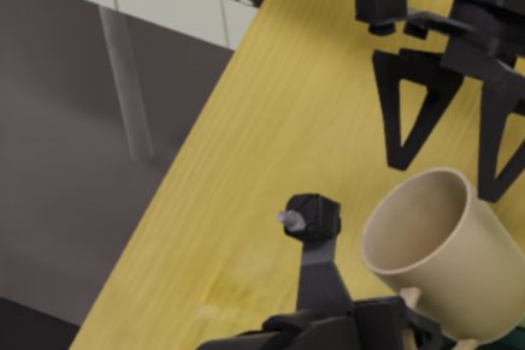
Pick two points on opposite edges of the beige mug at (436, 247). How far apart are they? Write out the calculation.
Actual span ≈ 12.2 cm
Edge pixels: (399, 183), (491, 341)
Apparent span = √((491 − 399)² + (341 − 183)²) = 183 px
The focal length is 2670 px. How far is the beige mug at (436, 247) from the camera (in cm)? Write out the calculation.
Depth = focal length × actual span / apparent span = 2670 × 12.2 / 183 = 178.0 cm
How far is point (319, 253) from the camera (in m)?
1.675
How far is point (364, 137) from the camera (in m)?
2.001
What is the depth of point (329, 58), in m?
2.042
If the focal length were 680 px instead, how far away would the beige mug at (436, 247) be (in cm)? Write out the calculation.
Depth = focal length × actual span / apparent span = 680 × 12.2 / 183 = 45.3 cm
